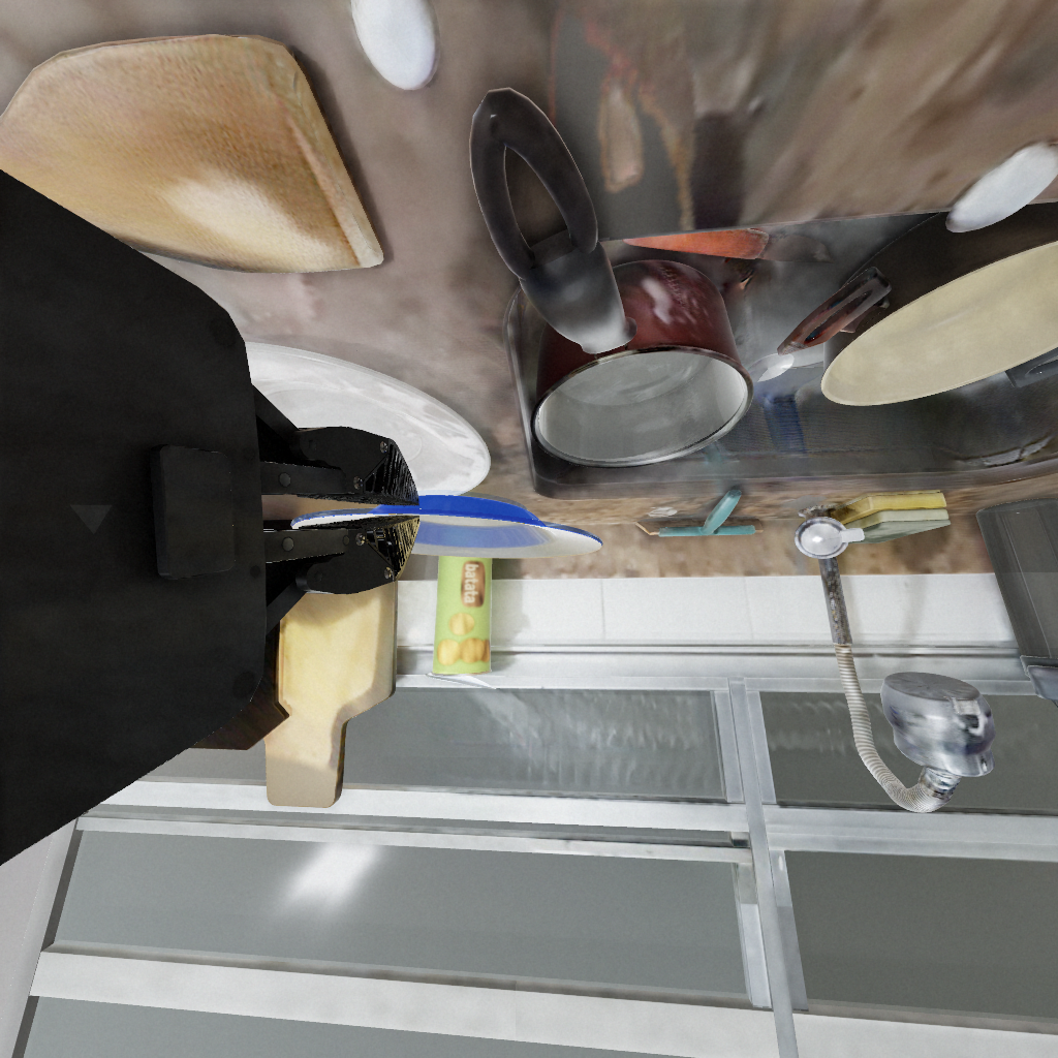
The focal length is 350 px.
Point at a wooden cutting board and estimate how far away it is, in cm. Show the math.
Position in the image: (328, 644)
Edge pixels: (279, 684), (386, 699)
Apparent size = sqrt((386 - 279)^2 + (699 - 684)^2) = 108 px
Physical size: about 15.8 cm
Depth = focal length * physical size / apparent size = 350 * 15.8 / 108 = 51.2 cm
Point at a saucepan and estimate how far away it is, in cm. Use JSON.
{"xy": [646, 398], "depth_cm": 42.1}
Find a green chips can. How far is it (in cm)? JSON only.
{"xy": [459, 589], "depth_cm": 45.4}
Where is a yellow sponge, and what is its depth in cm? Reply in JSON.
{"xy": [916, 501], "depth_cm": 40.2}
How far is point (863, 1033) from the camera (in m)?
0.383
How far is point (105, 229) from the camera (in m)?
0.125
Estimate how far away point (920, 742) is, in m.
0.243
